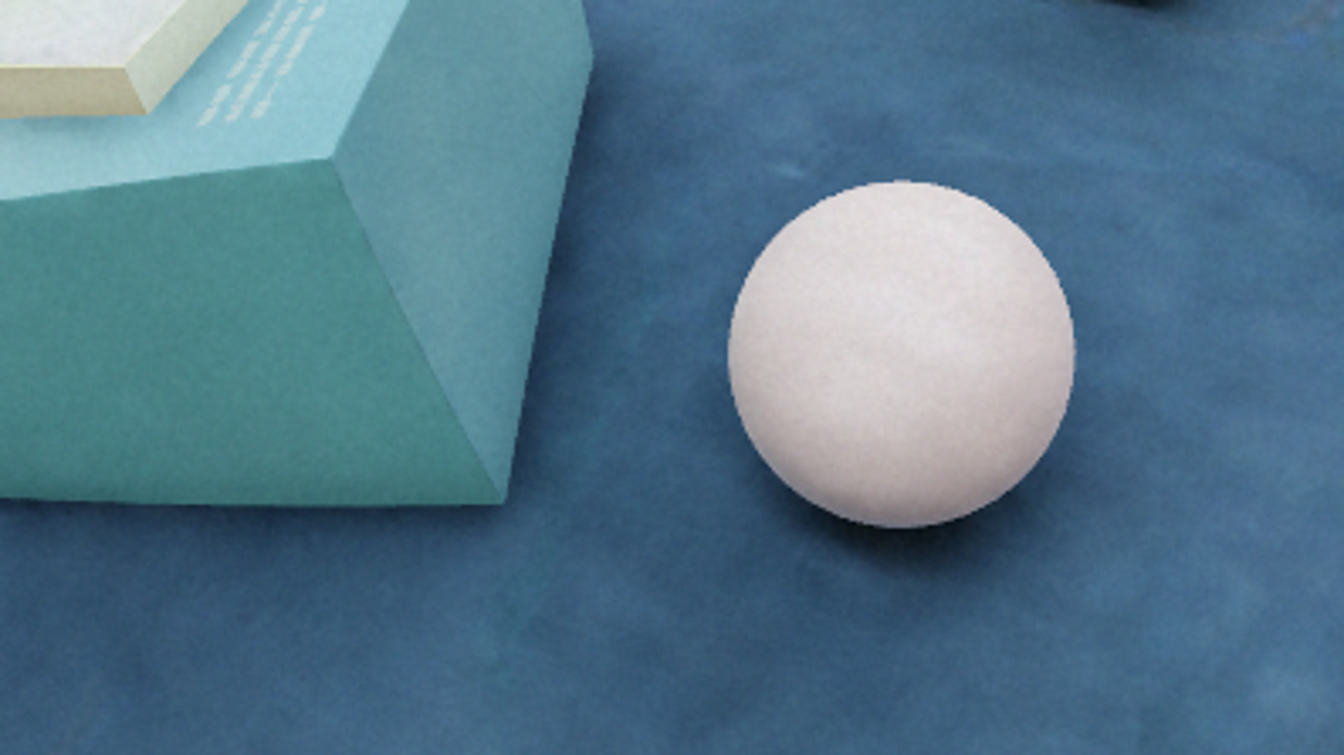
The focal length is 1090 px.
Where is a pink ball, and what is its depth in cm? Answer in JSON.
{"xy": [952, 370], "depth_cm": 16.9}
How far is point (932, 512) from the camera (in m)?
0.181
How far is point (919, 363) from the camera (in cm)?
16.8
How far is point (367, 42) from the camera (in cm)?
17.3
